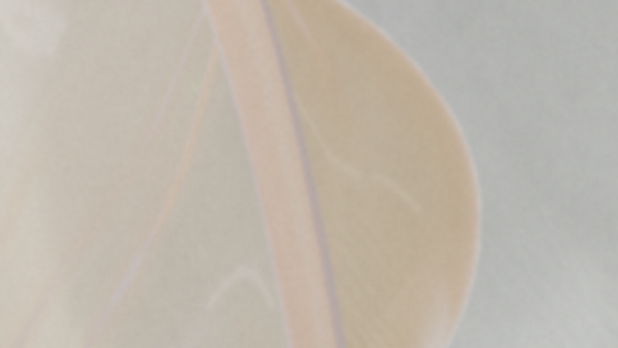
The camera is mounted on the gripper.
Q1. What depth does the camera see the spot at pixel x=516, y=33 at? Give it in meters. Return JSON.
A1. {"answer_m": 0.260}

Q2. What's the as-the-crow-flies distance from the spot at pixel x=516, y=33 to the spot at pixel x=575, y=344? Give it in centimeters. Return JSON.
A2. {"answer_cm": 7.0}

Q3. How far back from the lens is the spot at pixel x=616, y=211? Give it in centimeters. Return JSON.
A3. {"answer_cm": 24.0}

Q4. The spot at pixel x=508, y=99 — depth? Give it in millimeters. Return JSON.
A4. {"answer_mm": 265}

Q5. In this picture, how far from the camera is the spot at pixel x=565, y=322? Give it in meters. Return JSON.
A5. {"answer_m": 0.257}

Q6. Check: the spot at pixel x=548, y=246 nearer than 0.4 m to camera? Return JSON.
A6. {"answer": true}

